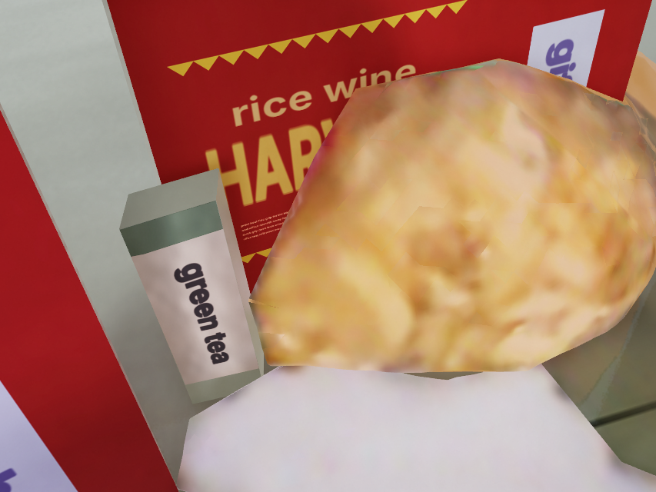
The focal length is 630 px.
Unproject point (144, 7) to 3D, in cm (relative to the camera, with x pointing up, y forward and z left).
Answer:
(10.1, 27.1, 7.8)

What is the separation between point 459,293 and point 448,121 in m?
0.088

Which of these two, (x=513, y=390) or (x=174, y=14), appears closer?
(x=174, y=14)

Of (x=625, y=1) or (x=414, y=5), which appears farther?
(x=625, y=1)

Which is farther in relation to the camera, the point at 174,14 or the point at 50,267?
the point at 174,14

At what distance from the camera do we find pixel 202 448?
31.0 cm

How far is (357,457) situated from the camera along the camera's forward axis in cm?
31.5

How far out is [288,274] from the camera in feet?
0.945

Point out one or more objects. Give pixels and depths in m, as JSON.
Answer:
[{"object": "golden-yellow bag", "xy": [543, 238], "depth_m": 0.300}, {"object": "green tea pack", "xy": [227, 357], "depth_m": 0.348}]

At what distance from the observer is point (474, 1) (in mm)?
331

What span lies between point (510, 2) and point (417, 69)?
0.199 ft

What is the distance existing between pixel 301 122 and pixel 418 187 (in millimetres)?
81

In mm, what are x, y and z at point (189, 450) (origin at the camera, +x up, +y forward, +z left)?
(-99, 310, 67)

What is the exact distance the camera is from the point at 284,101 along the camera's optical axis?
32.5 centimetres

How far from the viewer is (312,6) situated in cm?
29.9

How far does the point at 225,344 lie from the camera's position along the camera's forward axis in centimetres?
34.1

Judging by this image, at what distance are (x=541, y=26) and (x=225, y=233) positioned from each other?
214 mm

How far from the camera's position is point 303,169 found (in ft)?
1.171
